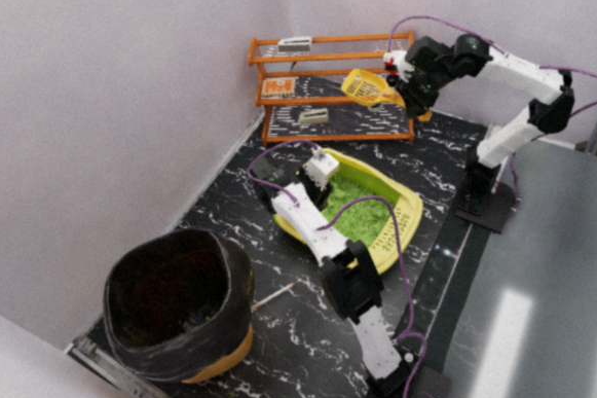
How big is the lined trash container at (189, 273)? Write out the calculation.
Real size ≈ 29.3 cm
Edge pixels: (153, 239), (207, 367)
Apparent size = sqrt((207 - 153)^2 + (367 - 239)^2) = 139 px
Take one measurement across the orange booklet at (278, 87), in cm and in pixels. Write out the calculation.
Real size ≈ 10.7 cm
Edge pixels: (262, 87), (294, 87)
Apparent size = 294 - 262 = 32 px
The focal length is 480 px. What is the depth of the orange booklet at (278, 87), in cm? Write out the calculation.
Depth = focal length * real size / apparent size = 480 * 10.7 / 32 = 160.5 cm
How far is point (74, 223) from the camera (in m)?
1.117
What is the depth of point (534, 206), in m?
1.338
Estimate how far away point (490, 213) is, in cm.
132.7
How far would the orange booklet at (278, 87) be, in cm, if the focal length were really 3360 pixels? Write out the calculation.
Depth = focal length * real size / apparent size = 3360 * 10.7 / 32 = 1123.5 cm
